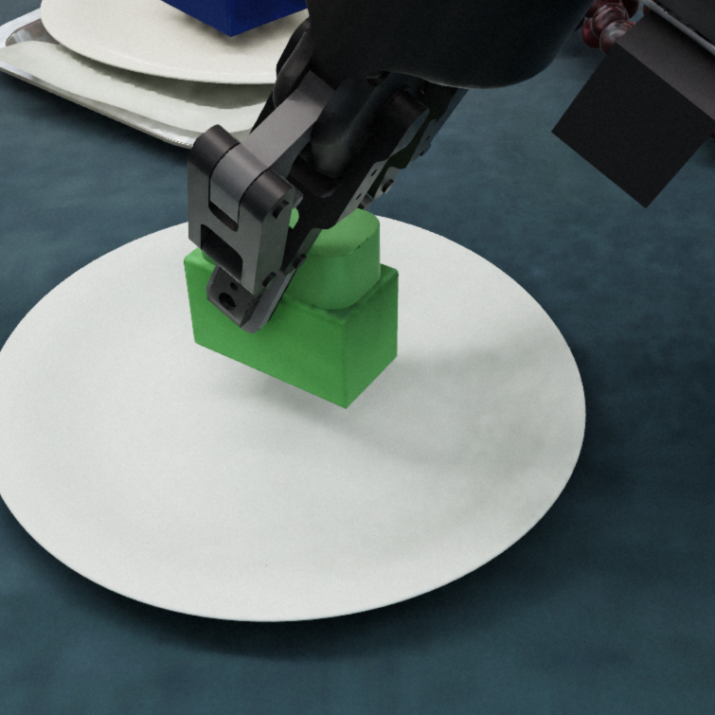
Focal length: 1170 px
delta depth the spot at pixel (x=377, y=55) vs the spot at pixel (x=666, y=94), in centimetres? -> 4.3 cm
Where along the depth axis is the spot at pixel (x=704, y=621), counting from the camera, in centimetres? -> 34.9 cm
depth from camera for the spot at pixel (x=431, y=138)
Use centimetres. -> 34.8 cm
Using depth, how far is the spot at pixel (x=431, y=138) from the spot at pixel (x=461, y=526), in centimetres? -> 11.8 cm
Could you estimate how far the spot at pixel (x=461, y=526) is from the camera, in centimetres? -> 35.8 cm
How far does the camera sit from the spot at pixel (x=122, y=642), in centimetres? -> 34.1 cm
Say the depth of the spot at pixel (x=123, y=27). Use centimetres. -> 62.5 cm
